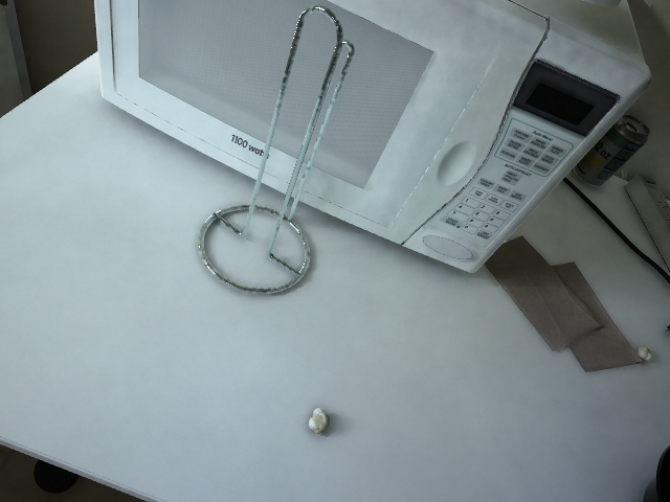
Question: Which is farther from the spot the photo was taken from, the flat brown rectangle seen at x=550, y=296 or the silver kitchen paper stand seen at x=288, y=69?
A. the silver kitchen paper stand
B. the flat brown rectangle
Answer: B.

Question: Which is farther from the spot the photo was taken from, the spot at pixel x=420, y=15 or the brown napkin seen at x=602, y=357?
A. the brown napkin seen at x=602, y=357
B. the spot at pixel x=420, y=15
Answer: A.

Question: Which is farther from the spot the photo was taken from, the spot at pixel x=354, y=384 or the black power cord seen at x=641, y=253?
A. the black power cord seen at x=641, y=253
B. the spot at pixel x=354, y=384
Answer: A.

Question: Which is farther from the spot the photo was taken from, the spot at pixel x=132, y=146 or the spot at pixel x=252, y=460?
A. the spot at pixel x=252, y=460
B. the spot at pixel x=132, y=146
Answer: B.

